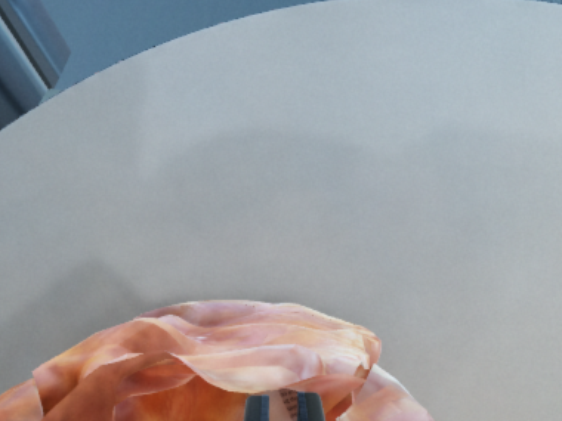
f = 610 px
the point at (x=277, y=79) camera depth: 42.3cm
